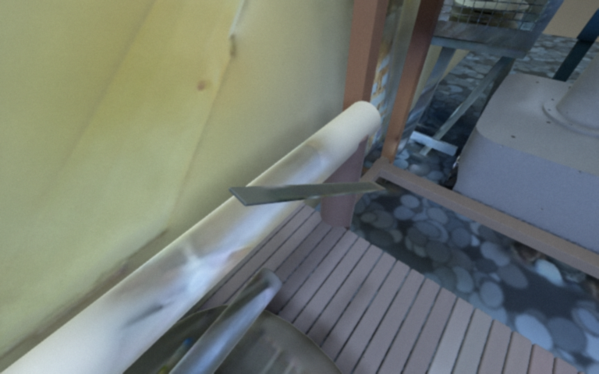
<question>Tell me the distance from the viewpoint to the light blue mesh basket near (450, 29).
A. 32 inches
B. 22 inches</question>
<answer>A. 32 inches</answer>
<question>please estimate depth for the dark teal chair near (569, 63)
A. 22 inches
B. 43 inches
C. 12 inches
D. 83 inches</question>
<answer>B. 43 inches</answer>
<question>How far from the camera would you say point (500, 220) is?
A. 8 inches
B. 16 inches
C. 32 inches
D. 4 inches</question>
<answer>C. 32 inches</answer>
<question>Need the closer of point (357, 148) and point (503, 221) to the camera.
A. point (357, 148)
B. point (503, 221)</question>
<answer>A. point (357, 148)</answer>
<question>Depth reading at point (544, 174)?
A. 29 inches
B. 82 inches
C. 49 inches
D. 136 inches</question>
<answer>A. 29 inches</answer>
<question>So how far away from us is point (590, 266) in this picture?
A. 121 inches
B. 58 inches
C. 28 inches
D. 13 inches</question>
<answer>C. 28 inches</answer>
